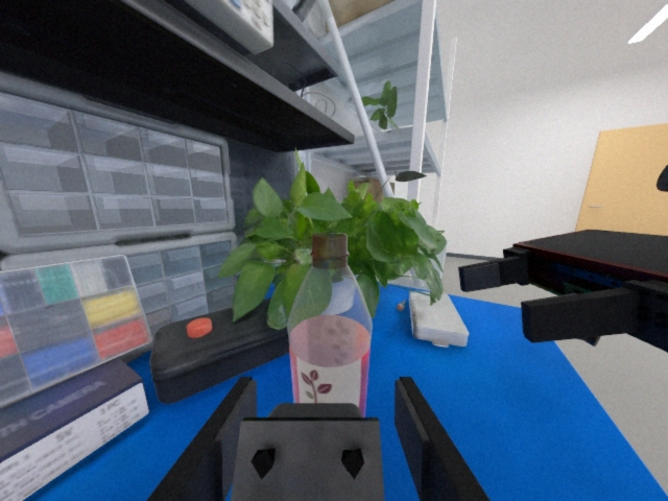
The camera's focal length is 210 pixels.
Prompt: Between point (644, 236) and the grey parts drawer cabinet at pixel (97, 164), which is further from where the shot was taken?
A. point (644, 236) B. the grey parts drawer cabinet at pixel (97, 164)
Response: B

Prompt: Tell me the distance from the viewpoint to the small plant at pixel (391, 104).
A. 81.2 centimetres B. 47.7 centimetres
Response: A

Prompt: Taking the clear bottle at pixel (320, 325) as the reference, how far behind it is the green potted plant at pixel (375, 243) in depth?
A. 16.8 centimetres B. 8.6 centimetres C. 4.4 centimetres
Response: A

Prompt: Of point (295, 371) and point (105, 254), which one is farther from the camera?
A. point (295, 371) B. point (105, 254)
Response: B

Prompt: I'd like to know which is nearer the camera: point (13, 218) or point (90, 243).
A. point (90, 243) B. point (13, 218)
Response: B

